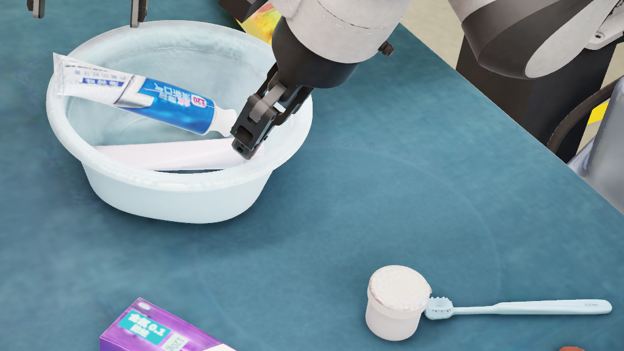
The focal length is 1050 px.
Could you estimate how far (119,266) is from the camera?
97.8 centimetres

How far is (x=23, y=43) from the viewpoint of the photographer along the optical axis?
1.22 meters

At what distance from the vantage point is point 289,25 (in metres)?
0.81

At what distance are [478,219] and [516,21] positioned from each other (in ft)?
1.26

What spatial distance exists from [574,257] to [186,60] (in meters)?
0.46

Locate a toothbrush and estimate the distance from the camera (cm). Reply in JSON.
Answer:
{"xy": [560, 306], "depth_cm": 99.2}

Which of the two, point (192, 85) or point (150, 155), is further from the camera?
point (192, 85)

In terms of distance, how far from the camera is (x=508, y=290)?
1.01m

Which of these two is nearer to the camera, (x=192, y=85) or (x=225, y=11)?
(x=192, y=85)

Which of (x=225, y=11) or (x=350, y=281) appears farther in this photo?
(x=225, y=11)

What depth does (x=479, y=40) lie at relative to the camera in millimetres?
757

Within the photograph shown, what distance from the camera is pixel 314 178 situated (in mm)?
1098

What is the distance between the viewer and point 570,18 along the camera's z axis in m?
0.73

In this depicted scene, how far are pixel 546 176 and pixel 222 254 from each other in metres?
0.38

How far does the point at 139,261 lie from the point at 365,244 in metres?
0.22

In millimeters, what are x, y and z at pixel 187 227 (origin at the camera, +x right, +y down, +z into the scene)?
(-122, 51, 1025)

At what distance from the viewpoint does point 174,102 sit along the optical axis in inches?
41.90

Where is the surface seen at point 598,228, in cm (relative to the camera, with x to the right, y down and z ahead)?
(29.8, 5.5, 109.0)
